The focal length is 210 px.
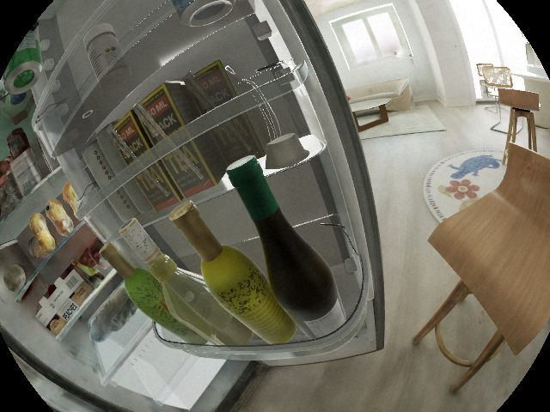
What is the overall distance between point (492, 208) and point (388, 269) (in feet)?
2.46

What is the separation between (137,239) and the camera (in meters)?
0.21

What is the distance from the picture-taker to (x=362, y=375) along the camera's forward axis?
1.945ft

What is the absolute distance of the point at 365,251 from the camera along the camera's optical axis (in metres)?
0.26

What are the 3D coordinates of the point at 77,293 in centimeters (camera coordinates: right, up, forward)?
(-60.1, -26.9, 39.0)

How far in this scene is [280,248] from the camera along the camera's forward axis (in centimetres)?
18.8

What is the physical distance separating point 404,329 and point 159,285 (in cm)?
94.1

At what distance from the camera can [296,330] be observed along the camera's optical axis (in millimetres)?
299

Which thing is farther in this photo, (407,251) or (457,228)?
(407,251)

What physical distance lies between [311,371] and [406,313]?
496mm

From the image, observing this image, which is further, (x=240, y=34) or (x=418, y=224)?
(x=418, y=224)

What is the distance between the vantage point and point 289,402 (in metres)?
0.59

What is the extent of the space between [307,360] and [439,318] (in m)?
0.48

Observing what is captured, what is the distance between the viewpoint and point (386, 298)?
2.791ft

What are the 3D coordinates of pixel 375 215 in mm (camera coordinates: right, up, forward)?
(148, -14, 280)

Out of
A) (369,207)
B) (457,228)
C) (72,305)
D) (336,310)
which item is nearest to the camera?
(336,310)

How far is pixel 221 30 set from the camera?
20.7 centimetres
